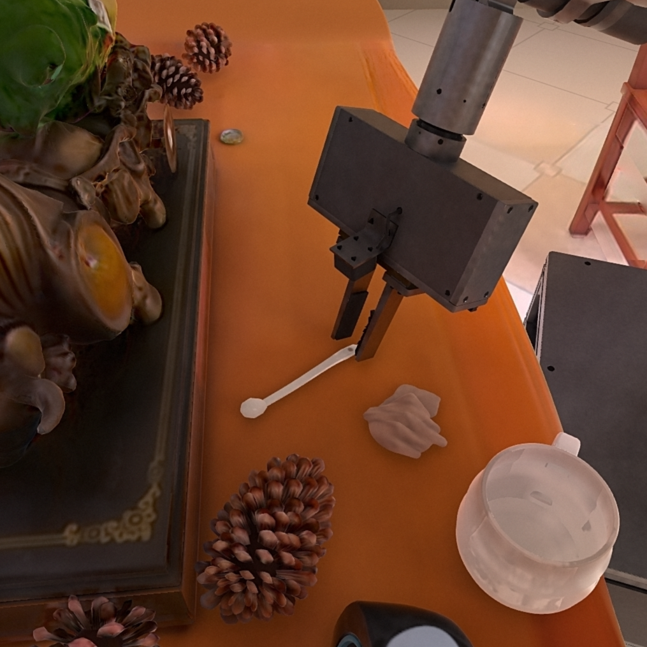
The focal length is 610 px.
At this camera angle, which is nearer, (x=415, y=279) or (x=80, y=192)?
(x=80, y=192)

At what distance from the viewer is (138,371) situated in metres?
0.425

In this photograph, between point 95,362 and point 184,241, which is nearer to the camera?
point 95,362

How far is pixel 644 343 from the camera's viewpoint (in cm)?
84.2

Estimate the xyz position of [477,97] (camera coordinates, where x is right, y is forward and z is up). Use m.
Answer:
(0.100, 0.397, 0.147)

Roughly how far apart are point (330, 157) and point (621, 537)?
1.641ft

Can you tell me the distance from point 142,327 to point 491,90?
0.969 feet

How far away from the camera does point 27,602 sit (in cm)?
32.6

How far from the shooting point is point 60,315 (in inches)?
13.37

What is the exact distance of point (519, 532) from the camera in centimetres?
41.3

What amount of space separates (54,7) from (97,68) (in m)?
0.089

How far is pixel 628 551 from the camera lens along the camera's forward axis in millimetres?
635

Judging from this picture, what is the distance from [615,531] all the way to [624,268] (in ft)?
2.352

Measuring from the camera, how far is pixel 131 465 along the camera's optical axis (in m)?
0.374

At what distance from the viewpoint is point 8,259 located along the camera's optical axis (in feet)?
1.007

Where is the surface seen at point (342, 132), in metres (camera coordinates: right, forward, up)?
(0.015, 0.465, 0.146)

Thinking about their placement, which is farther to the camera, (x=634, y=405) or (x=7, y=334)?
(x=634, y=405)
